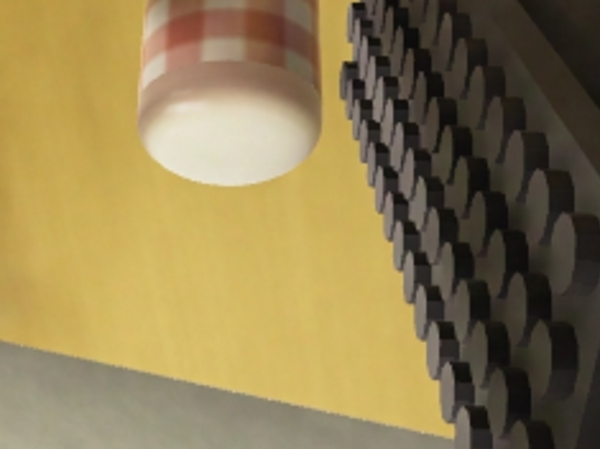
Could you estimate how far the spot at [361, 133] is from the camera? 10.1 cm
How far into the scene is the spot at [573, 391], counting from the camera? 5.5 cm
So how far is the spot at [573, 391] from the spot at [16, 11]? 28.3 cm
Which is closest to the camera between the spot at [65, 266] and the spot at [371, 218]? The spot at [371, 218]
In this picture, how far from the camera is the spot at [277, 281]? 33.1 cm
